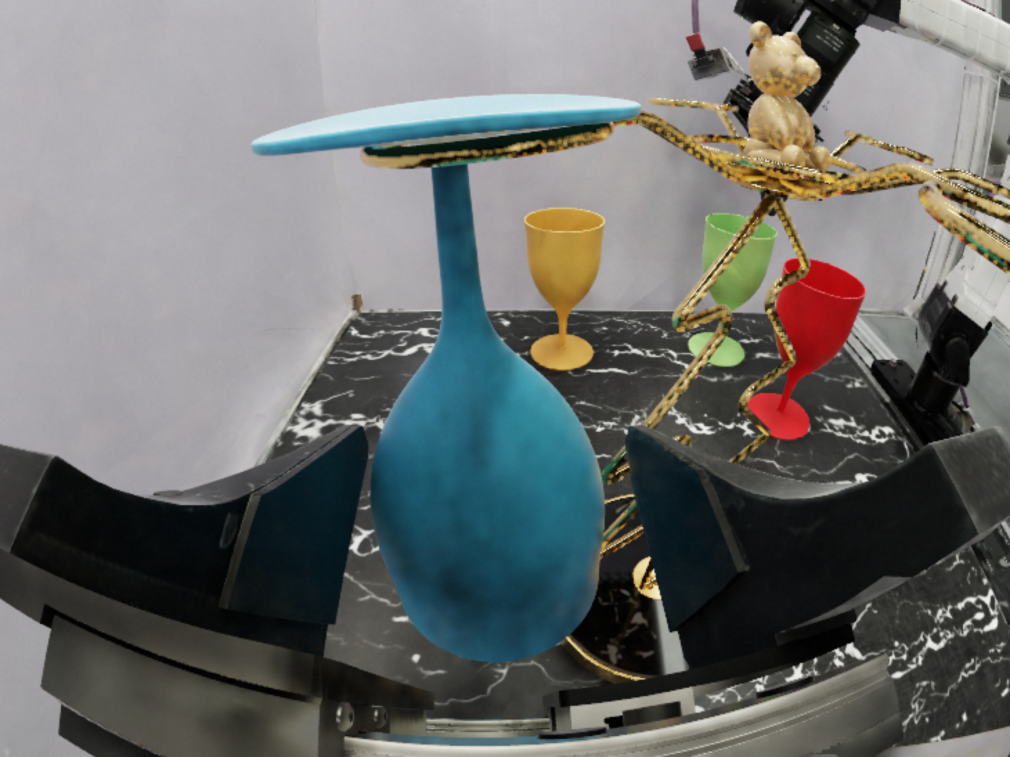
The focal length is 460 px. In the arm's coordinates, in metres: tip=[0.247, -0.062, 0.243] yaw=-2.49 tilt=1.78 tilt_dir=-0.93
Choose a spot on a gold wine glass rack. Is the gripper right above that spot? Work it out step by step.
Gold wine glass rack: pixel (787, 128)
Going straight down, the gripper lands at: (516, 652)
Error right in the picture ≈ 0.093 m
Error up in the picture ≈ 0.023 m
Picture right, in the arm's axes = (cos(yaw), sin(yaw)) = (cos(-2.49), sin(-2.49)) = (-0.795, -0.606)
Picture up, in the arm's axes = (-sin(yaw), cos(yaw)) = (0.606, -0.795)
Move = error right × picture right + error up × picture up = 0.093 × (-0.795, -0.606) + 0.023 × (0.606, -0.795) = (-0.060, -0.075) m
New position = tip + move = (0.247, -0.062) + (-0.060, -0.075) = (0.187, -0.137) m
Distance to move = √((-0.060)² + (-0.075)²) = 0.096 m
Lined up (within 0.02 m)? 0.096 ≥ 0.02, so no
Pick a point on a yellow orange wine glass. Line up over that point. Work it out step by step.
Yellow orange wine glass: pixel (548, 233)
Going straight down, the gripper lands at: (516, 652)
Error right in the picture ≈ 0.050 m
Error up in the picture ≈ 0.315 m
Picture right, in the arm's axes = (cos(yaw), sin(yaw)) = (cos(-2.49), sin(-2.49)) = (-0.795, -0.606)
Picture up, in the arm's axes = (-sin(yaw), cos(yaw)) = (0.606, -0.795)
Move = error right × picture right + error up × picture up = 0.050 × (-0.795, -0.606) + 0.315 × (0.606, -0.795) = (0.151, -0.281) m
New position = tip + move = (0.247, -0.062) + (0.151, -0.281) = (0.398, -0.343) m
Distance to move = √(0.151² + (-0.281)²) = 0.319 m
Lined up already (within 0.02 m)? 0.319 ≥ 0.02, so no
